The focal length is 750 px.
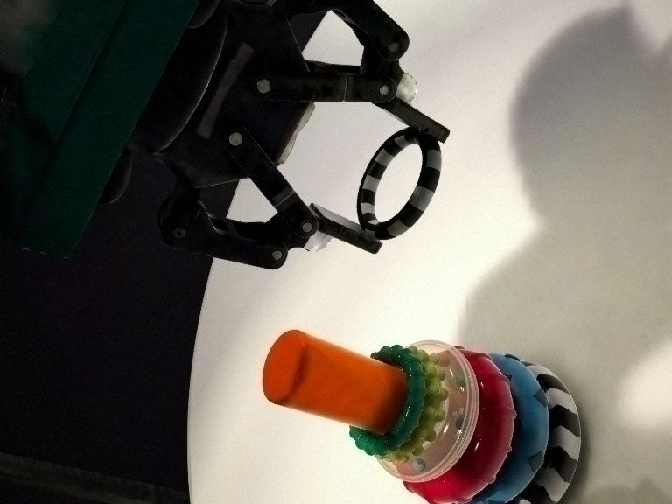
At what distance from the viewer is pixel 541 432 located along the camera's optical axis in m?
0.43

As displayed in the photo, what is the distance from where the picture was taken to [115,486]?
142.9 centimetres

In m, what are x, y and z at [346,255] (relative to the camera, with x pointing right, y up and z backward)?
(0.011, -0.004, -0.746)

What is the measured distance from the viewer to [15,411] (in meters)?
1.32

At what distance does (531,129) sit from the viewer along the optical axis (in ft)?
1.95

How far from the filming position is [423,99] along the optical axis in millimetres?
736

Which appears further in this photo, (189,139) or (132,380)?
(132,380)

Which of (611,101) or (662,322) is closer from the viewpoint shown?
(662,322)

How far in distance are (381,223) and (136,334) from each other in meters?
1.21

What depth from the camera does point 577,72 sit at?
577mm

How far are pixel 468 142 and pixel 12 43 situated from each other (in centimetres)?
45.9

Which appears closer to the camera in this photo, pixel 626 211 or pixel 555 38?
pixel 626 211

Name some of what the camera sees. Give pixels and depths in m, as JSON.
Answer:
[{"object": "clear ring", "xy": [460, 429], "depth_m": 0.409}, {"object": "orange stand", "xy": [368, 393], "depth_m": 0.402}, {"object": "green ring", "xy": [398, 434], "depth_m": 0.405}]

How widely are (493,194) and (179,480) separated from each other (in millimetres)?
1087

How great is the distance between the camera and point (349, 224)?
1.232 ft

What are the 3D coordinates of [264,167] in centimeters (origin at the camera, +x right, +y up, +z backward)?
(-3.1, 3.7, -32.9)

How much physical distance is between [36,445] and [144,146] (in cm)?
118.4

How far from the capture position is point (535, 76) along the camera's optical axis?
61.4 cm
